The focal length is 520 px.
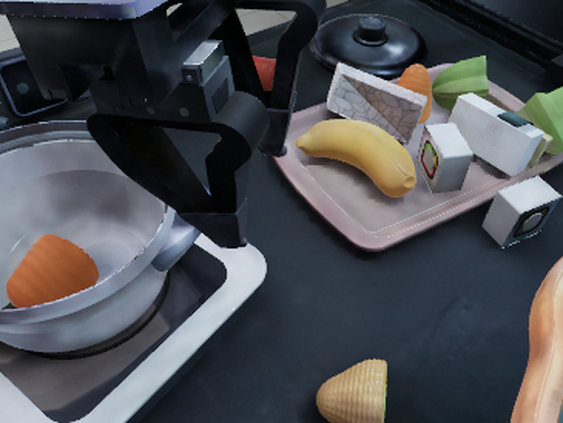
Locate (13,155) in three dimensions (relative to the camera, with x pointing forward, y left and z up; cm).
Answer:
(28.2, 14.1, 2.9)

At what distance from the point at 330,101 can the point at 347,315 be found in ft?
0.613

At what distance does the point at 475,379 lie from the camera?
11.26 inches

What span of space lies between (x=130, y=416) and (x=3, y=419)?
0.055 m

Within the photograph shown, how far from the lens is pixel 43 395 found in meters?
0.244

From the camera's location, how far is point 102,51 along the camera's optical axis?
4.95 inches

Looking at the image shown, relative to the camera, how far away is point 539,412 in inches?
5.81

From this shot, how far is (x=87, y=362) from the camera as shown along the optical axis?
10.06 inches

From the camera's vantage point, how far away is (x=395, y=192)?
1.183 feet

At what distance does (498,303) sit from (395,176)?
0.106 metres

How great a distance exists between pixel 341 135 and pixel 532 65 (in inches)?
10.29

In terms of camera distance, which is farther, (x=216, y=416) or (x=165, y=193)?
(x=216, y=416)

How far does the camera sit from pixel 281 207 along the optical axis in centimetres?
37.3

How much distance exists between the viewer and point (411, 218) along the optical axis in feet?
1.196

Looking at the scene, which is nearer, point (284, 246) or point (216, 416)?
point (216, 416)

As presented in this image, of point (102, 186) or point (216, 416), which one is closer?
point (216, 416)

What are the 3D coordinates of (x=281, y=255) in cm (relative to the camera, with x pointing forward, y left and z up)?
(34.3, 0.0, -2.9)
